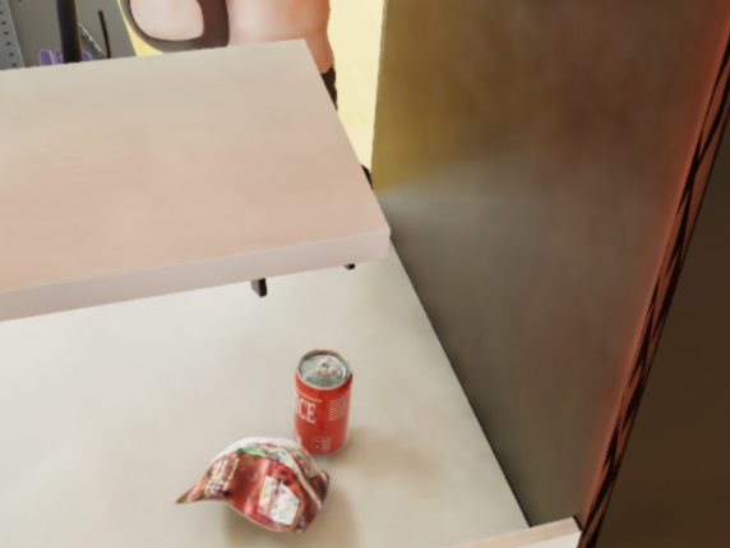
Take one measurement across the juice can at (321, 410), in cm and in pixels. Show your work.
Actual size ≈ 11.1 cm
Opposite edges: (320, 454), (323, 348)
Size in the image = sqrt((323 - 320)^2 + (454 - 348)^2) = 106 px
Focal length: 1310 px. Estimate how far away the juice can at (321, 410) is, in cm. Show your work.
Depth = focal length * actual size / size in the image = 1310 * 11.1 / 106 = 137.2 cm
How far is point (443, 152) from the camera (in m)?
1.352
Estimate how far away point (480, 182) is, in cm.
126.7
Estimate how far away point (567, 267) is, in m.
1.113
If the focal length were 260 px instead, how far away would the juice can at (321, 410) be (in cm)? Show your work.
Depth = focal length * actual size / size in the image = 260 * 11.1 / 106 = 27.2 cm
